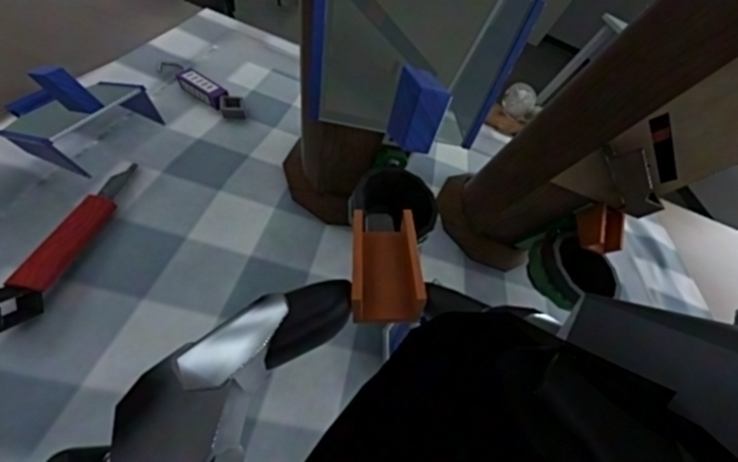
Any idea how far the green ring holder @ <388, 154> is from the balance @ <188, 78>? In meters, please.
Answer:
0.262 m
Now find how far the spot at pixel <200, 93> is from the spot at pixel <110, 38>. In meters, please.
Answer:
0.150 m
Estimate depth: the green ring holder @ <388, 154>. In meters, please.
Answer:
0.169 m
Need the farther of the panel @ <40, 130> and the balance @ <188, 78> from the camera.
Answer:
the balance
